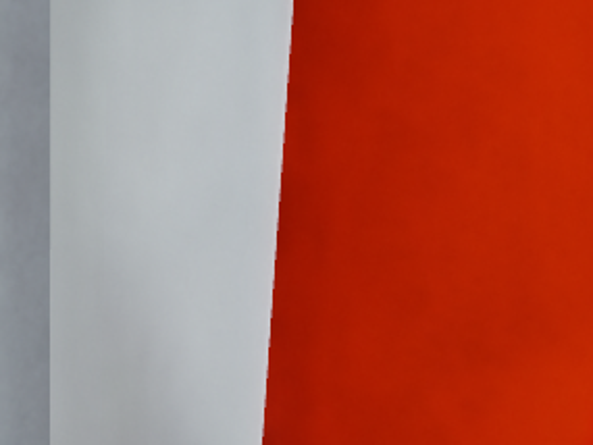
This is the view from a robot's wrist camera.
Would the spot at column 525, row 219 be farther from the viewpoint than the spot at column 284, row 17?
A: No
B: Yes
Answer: B
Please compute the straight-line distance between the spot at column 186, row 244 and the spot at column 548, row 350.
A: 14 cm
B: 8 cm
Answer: B
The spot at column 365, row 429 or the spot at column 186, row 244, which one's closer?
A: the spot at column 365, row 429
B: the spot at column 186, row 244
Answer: B
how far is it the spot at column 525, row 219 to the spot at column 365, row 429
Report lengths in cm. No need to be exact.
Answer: 3 cm
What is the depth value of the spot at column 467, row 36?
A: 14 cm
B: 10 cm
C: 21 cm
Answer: A
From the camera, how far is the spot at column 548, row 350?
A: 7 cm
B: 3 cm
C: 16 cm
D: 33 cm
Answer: C
